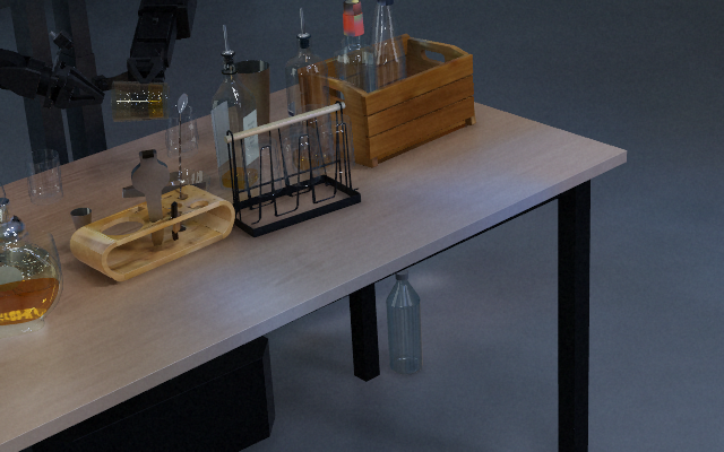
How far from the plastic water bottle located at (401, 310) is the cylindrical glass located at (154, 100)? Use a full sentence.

distance from the cylindrical glass located at (154, 100) to the plastic water bottle located at (401, 310) is roughly 1.03 m

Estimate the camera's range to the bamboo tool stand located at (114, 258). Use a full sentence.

In camera coordinates, the bamboo tool stand located at (114, 258) has a depth of 2.64 m.

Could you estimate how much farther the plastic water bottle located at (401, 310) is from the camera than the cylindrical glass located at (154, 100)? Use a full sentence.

The offset in depth of the plastic water bottle located at (401, 310) relative to the cylindrical glass located at (154, 100) is 0.80 m.

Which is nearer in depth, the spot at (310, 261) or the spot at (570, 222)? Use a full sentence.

Between the spot at (570, 222) and the spot at (310, 261), the nearer to the camera turns out to be the spot at (310, 261).

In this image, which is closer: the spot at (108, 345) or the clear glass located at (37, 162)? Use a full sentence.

When the spot at (108, 345) and the clear glass located at (37, 162) are compared by distance to the camera, the closer is the spot at (108, 345).

